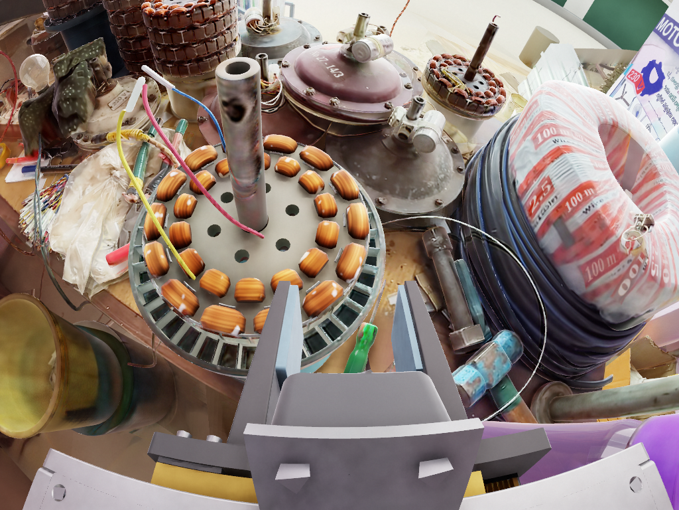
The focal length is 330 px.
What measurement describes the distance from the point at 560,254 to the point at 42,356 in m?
0.992

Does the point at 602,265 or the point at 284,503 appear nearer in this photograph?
the point at 284,503

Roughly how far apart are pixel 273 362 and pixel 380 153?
319 millimetres

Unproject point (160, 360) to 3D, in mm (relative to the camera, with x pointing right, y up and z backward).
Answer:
(-551, -324, -892)

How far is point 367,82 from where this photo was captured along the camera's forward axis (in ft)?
1.153

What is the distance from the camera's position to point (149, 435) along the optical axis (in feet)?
2.761

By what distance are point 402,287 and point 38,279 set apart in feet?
4.968

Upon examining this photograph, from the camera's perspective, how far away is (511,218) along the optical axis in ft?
1.060

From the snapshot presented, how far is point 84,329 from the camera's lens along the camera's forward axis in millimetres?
647

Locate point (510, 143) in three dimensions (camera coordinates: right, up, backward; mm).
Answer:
(214, 140, -364)

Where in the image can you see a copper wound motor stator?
(272,194)

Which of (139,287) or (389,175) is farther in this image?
(389,175)

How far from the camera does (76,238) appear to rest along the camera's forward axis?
0.965 ft

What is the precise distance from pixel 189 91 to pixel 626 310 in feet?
1.942

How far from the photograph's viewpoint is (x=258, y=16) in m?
0.417

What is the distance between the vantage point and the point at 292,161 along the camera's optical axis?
7.14 inches

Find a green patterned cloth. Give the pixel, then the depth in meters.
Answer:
(62, 115), 0.308 meters

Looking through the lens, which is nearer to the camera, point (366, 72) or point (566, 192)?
point (566, 192)

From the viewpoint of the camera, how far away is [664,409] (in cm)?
16.2
